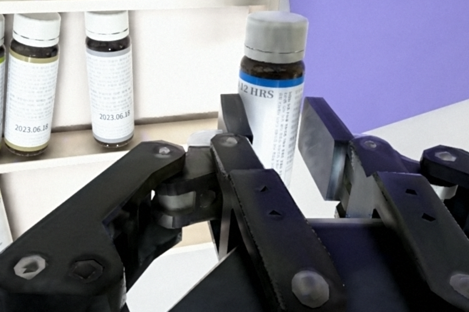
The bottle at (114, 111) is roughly 2.3cm across.
